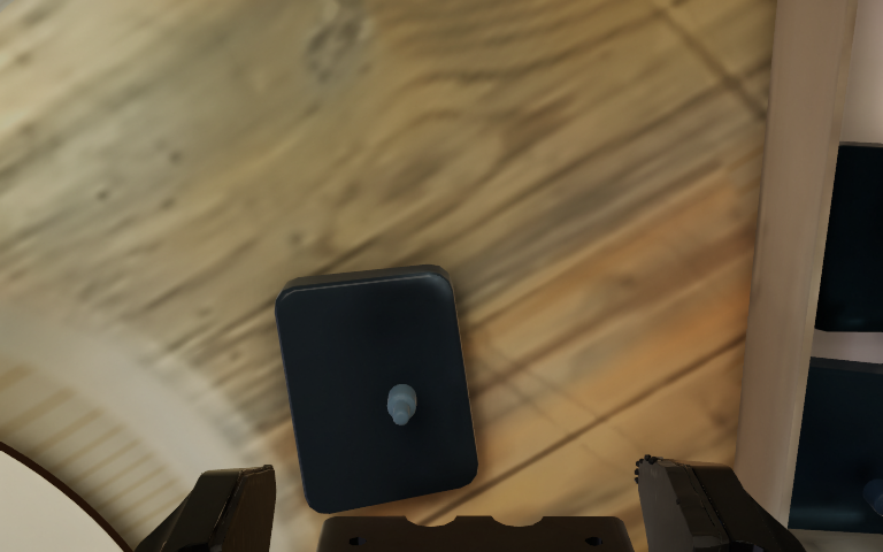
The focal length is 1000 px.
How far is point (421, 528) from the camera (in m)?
0.113
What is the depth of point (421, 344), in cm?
25.8
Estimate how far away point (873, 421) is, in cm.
26.3
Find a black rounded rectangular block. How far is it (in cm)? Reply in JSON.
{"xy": [358, 392], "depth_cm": 26.1}
